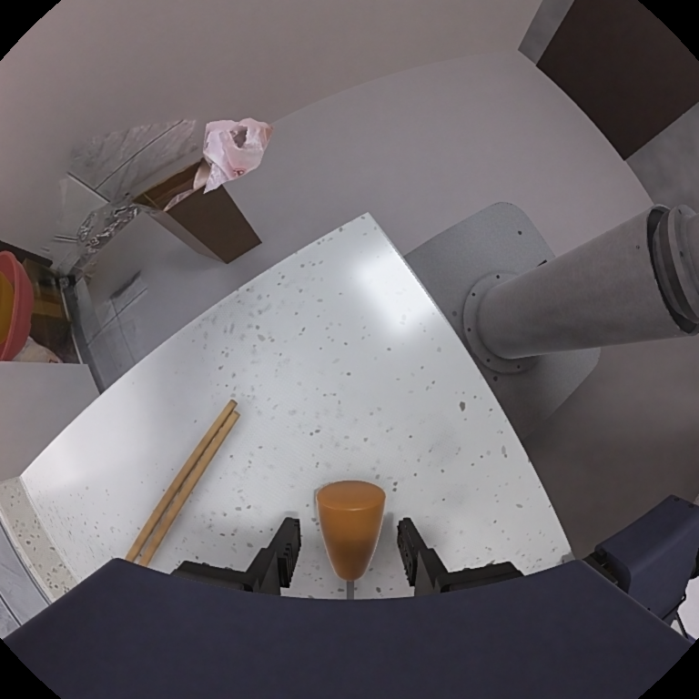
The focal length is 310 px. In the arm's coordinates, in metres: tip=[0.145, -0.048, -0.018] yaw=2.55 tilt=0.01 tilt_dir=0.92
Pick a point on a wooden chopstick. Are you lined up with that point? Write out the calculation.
Wooden chopstick: pixel (166, 524)
Where the gripper would land: (348, 513)
Error right in the image ≈ -0.115 m
Error up in the image ≈ -0.018 m
Image right, in the arm's axes = (cos(yaw), sin(yaw)) = (cos(2.55), sin(2.55)) = (-0.830, 0.558)
Image up, in the arm's axes = (-sin(yaw), cos(yaw)) = (-0.558, -0.830)
Move = error right × image right + error up × image up = -0.115 × (-0.830, 0.558) + (-0.018) × (-0.558, -0.830) = (0.105, -0.049) m
Target = tip + move = (0.145, -0.048) + (0.105, -0.049) = (0.250, -0.097) m
Distance to move = √(0.105² + (-0.049)²) = 0.116 m
Lined up (within 0.02 m)? 0.116 ≥ 0.02, so no
